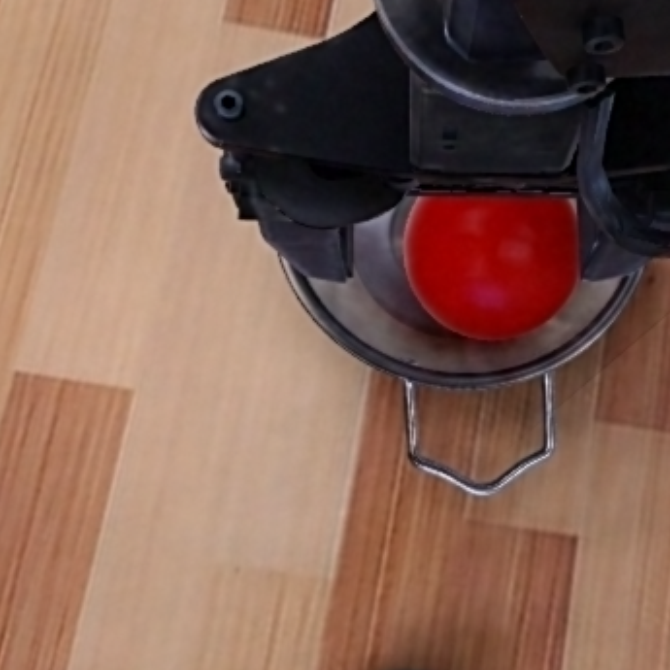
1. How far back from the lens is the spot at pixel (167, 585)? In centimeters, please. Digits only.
27.0
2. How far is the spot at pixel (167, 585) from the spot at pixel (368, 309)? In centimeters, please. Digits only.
8.6
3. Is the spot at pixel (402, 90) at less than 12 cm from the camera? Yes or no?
No
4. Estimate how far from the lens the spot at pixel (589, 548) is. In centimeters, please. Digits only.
26.6
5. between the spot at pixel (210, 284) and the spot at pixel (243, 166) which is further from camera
spot at pixel (210, 284)
